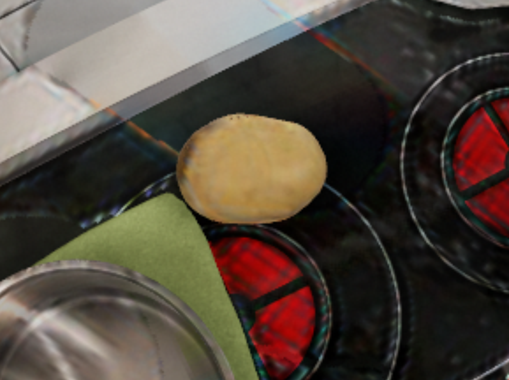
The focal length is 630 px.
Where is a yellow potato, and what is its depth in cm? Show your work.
Location: (284, 171)
Endpoints: (176, 168), (325, 168)
Span in pixels = 325 - 176 = 149 px
True span ~ 4.8 cm
Depth = focal length * true span / span in pixels = 630 * 4.8 / 149 = 20.3 cm
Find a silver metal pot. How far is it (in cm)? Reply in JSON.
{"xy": [87, 368], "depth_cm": 19.3}
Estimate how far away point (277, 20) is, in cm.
24.4
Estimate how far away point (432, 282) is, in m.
0.21
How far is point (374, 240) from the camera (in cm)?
21.1
